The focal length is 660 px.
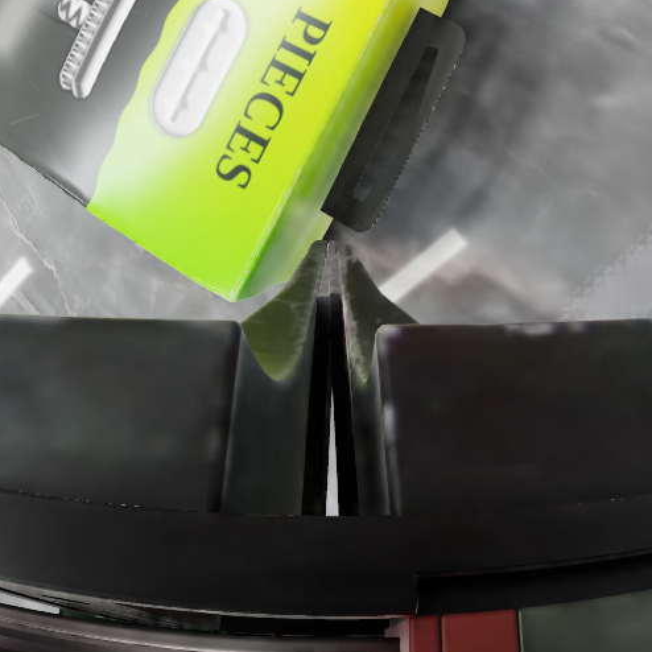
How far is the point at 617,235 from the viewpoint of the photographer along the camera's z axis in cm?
16.3

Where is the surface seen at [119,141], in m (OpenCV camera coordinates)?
(-0.048, -0.041, 0.140)

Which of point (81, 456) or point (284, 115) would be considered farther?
point (284, 115)

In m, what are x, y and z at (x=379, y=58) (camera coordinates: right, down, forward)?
(0.012, -0.057, 0.133)

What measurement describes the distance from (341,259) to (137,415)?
0.099 m

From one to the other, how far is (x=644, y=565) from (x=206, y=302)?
0.181 m

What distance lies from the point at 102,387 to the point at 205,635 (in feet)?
0.050

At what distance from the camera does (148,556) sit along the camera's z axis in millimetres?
30

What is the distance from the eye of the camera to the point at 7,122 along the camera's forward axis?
14.9 cm

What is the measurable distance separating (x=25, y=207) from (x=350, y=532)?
0.725 feet

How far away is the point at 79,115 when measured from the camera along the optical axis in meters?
0.142

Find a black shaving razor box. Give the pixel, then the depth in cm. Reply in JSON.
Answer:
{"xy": [214, 94], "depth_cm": 13.1}

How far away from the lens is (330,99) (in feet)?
0.411

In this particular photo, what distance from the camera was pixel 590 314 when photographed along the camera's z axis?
17.0 centimetres

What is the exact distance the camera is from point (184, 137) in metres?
0.135

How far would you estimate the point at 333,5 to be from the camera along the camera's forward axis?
0.121 meters
